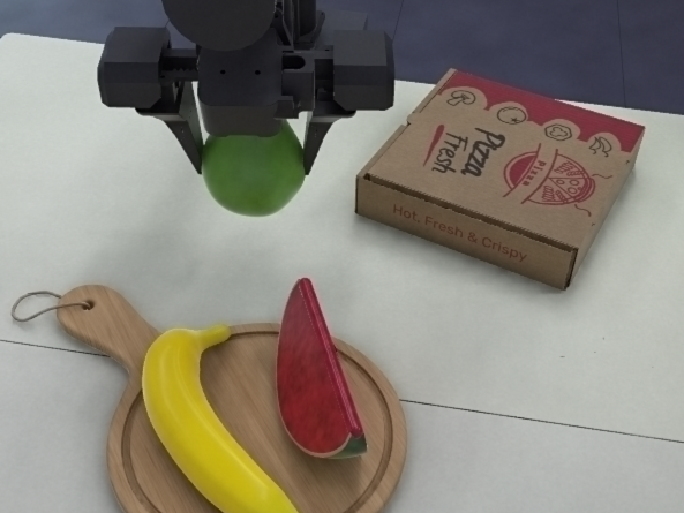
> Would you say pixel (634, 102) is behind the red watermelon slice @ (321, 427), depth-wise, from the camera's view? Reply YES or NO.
YES
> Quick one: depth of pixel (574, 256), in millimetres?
around 683 mm
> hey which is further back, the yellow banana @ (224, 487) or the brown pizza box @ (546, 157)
the brown pizza box
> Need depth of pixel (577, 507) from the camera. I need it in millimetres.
around 565 mm
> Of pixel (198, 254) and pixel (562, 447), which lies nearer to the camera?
pixel (562, 447)
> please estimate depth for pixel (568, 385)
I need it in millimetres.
around 636 mm
